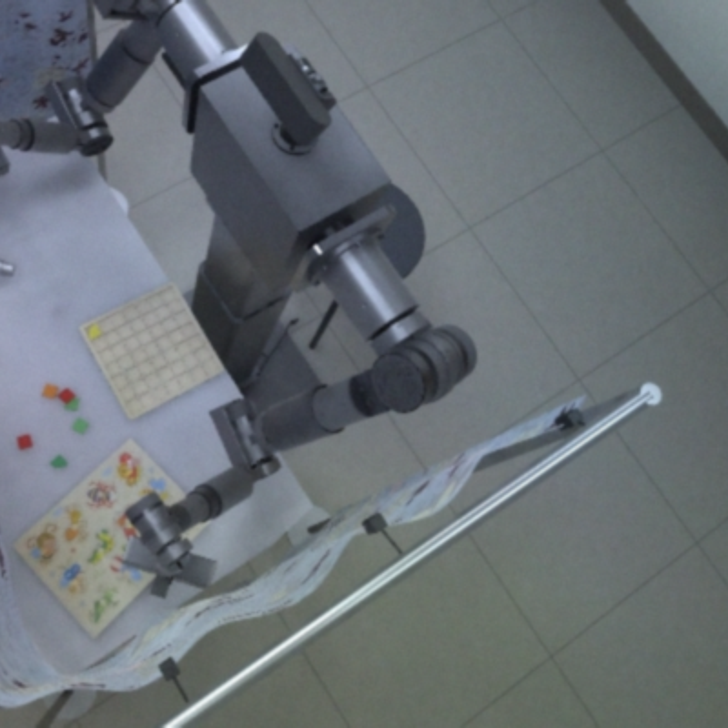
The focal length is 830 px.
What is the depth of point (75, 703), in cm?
218.0
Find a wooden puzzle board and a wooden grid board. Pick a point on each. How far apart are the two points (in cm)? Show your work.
Wooden puzzle board: pixel (84, 599), depth ≈ 155.8 cm
Wooden grid board: pixel (162, 326), depth ≈ 172.3 cm
Offset in the image plane ≈ 53.5 cm
Depth offset = 172.3 − 155.8 = 16.5 cm
Distance = √(offset in the image plane² + depth offset²) = √(53.5² + 16.5²) = 56.0 cm
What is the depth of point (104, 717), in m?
2.191
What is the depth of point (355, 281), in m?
1.249
